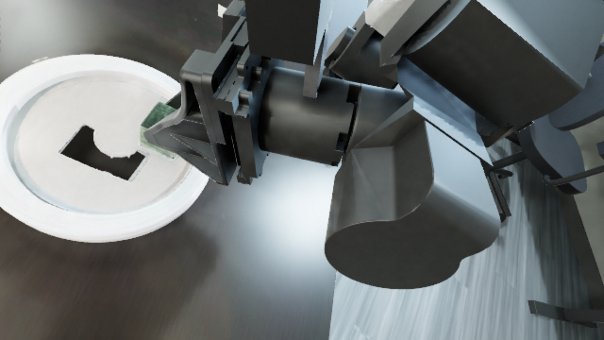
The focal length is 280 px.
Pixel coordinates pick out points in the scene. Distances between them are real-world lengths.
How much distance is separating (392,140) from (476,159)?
3.8 centimetres

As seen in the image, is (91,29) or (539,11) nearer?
(539,11)

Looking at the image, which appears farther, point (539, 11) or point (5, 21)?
point (5, 21)

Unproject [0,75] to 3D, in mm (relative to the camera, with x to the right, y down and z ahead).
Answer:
(-274, -86, 257)

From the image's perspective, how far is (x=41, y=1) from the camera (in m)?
0.297

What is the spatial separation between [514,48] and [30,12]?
0.418 meters

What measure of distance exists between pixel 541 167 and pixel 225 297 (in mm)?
1649

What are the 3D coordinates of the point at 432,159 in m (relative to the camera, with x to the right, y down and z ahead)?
(0.049, -0.004, 0.105)

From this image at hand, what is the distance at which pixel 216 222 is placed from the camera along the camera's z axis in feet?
0.966

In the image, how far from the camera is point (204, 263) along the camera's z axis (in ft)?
0.901

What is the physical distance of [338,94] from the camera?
6.51 inches

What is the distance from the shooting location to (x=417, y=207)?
0.322ft

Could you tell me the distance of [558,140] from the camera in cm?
149.5

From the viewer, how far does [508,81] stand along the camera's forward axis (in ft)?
0.406

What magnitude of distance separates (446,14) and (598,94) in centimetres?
155.0

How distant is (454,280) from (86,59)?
1.673 m

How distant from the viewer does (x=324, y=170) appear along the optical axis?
38.3cm

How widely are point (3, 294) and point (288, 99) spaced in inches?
9.96

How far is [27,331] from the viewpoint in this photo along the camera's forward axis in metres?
0.206

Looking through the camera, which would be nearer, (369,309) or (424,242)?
(424,242)

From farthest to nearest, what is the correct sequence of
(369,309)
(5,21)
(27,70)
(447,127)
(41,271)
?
1. (369,309)
2. (5,21)
3. (27,70)
4. (41,271)
5. (447,127)

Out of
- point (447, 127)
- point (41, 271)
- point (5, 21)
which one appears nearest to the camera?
point (447, 127)

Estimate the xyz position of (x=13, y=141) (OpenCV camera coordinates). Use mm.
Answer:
(-235, -23, 230)
